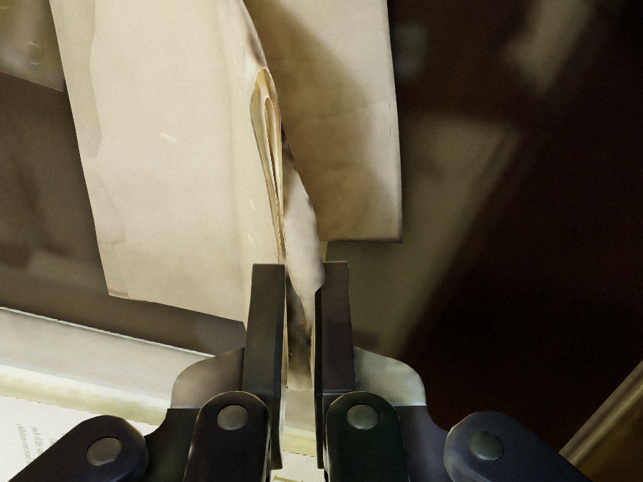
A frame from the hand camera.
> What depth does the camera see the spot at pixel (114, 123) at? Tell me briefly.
About 19.1 centimeters.
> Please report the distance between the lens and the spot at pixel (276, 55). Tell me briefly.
Around 17.6 centimeters.
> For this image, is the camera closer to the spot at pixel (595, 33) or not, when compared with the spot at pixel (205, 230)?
yep
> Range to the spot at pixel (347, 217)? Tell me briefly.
20.4 centimeters.
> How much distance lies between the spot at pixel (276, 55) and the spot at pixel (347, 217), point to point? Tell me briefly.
Around 5.2 centimeters, point to point.
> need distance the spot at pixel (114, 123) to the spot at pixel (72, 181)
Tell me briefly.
Straight line: 3.1 centimeters.
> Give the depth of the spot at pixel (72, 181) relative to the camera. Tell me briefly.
Roughly 21.1 centimeters.
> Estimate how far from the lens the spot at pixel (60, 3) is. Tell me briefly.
About 17.2 centimeters.
